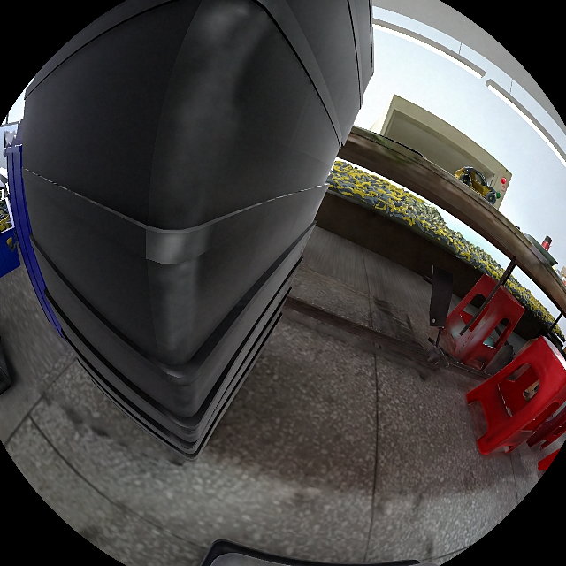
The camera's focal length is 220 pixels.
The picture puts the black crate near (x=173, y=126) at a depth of 0.050 meters.
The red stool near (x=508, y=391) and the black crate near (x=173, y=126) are 1.583 meters apart.
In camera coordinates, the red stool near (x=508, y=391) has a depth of 0.673 meters.
